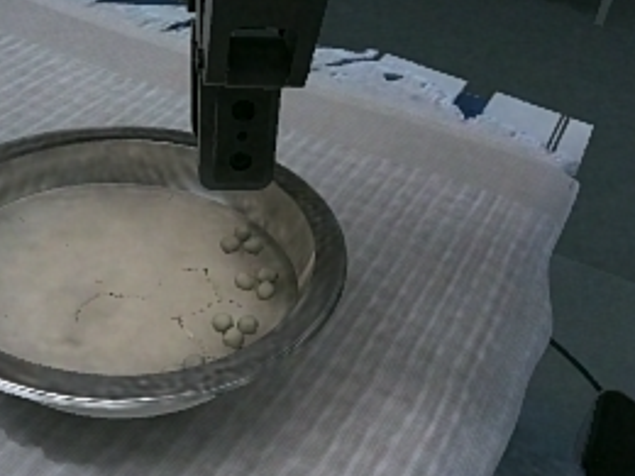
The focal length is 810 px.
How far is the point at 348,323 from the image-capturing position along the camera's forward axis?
29.1 cm

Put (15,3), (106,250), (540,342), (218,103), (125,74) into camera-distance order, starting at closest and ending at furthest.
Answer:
(218,103), (106,250), (540,342), (125,74), (15,3)

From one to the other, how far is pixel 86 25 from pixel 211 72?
0.299m

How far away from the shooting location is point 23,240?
0.269 meters

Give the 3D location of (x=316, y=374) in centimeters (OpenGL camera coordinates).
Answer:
(0.0, -4.6, -26.9)

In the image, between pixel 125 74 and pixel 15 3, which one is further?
pixel 15 3

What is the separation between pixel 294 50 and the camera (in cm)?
18.9

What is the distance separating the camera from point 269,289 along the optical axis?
259mm

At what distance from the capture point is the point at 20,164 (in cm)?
28.2

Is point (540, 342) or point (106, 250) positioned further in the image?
point (540, 342)

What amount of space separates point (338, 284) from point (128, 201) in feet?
0.305

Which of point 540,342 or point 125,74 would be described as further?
point 125,74

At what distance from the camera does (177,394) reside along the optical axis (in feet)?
0.665

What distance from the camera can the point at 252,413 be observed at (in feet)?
0.826

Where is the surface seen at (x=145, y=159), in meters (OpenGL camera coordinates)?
(-0.063, 0.028, -0.302)

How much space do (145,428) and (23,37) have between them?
275 millimetres

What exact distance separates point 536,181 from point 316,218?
0.159 m

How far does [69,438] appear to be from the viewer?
0.237 metres

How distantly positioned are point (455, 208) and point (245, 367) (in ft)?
0.574

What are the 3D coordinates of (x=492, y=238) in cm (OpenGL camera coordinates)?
(7.5, 0.0, -34.6)

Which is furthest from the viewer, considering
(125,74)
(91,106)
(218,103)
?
(125,74)

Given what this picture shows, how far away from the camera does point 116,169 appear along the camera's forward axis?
30.2cm

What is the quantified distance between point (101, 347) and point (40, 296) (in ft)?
0.097
